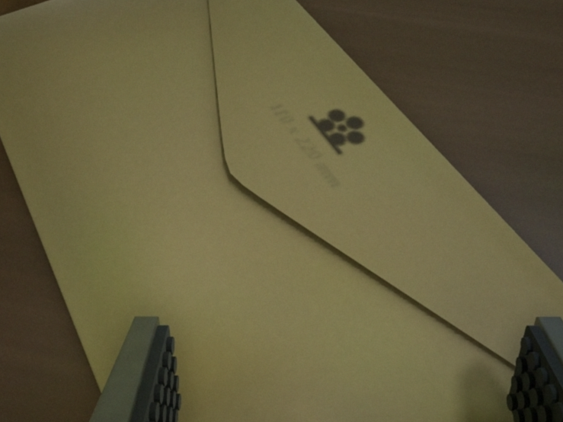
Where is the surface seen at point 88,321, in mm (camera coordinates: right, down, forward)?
(-45, 26, 142)

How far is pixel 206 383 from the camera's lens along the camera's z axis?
13.3 cm

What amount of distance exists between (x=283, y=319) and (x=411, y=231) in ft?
0.131

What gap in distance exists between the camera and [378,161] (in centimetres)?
16.7

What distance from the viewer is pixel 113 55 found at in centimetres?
19.7

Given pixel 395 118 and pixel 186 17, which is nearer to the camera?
pixel 395 118

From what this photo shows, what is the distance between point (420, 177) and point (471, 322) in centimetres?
4.4

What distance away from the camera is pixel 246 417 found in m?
0.129

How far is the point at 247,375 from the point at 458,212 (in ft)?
0.226

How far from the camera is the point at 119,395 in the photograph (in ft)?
0.311

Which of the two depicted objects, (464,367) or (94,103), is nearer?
(464,367)

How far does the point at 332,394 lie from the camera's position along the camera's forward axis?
0.431 feet

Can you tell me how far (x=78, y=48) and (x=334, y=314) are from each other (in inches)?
4.92

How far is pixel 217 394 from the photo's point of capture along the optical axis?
0.433 ft

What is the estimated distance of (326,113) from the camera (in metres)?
0.178

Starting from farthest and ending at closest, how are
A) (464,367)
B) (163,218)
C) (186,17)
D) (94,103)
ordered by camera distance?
(186,17), (94,103), (163,218), (464,367)

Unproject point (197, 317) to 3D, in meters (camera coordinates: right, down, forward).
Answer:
(-0.020, 0.025, 0.143)

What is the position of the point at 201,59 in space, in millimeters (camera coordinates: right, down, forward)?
(-26, -49, 195)

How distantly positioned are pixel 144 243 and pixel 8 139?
0.188 ft

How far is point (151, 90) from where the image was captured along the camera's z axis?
0.187 meters

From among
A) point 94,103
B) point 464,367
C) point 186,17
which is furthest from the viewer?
point 186,17

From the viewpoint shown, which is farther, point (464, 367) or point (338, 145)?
point (338, 145)
